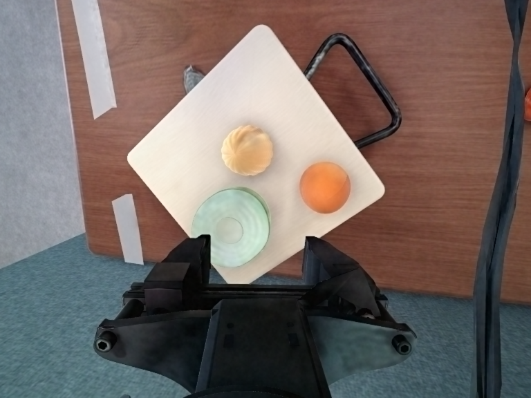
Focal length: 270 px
### What lateral offset separates the halved green vegetable from the gripper's fingertips (metres)?
left by 0.014

### Does the drawer at 385,133 lie left or right of the jaws?
right

### how far forward along the approach axis is the halved green vegetable relative to the finger tips
(Unit: metres)
0.034

### From the jaws, how far left or right is the surface at 221,222 (metres)?
left by 0.025

### Would a move to the left bring the gripper in line with the surface at 508,293?
no

### how much distance between gripper fingers and the surface at 63,352
(Unit: metres)
0.207

